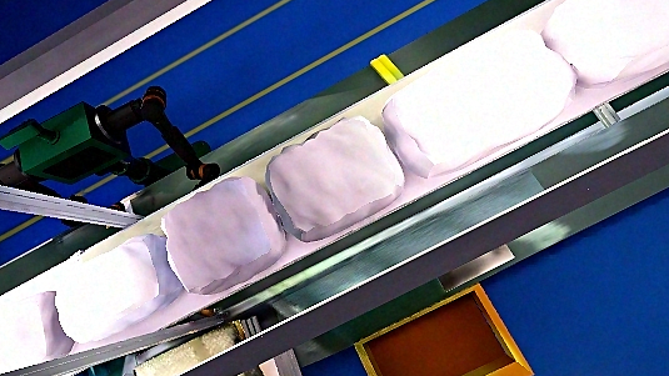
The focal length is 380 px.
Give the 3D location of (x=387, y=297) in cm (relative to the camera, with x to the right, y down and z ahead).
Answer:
(7.2, 15.4, 55.7)

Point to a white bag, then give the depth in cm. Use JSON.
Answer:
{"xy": [116, 287], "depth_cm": 118.2}

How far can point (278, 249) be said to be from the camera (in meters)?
1.177

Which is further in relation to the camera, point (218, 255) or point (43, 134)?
point (43, 134)

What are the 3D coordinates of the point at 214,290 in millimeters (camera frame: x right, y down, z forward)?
(-377, 318, 1186)

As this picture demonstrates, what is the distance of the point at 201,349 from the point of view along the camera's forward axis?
138.8 cm

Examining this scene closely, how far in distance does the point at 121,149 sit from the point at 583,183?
161.2 cm

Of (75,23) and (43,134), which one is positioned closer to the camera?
(75,23)

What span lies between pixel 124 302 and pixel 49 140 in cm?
73.9

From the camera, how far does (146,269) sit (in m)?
1.184

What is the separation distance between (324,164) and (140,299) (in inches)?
28.04

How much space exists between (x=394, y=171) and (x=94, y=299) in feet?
3.387

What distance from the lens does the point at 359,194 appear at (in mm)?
1146

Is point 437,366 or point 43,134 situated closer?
point 43,134

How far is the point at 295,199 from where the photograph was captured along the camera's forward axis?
1174mm

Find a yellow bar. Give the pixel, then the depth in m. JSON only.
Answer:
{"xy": [380, 65], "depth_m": 1.763}

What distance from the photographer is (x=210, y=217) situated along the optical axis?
117.3 cm

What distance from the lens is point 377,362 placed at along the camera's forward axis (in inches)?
71.60

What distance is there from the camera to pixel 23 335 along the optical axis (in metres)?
1.212
